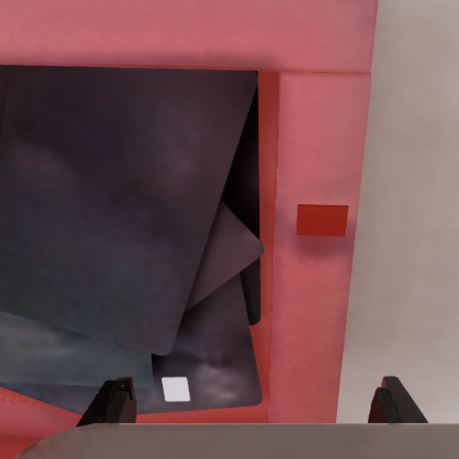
The spot at (x=455, y=239) lies roughly 7.8 centimeters from the fingertips.
Aligning the TCP with the spot at (x=76, y=379) requires a shift to the left.
Along where the gripper points, the separation between its tips and the spot at (x=76, y=379) is 3.8 centimeters.
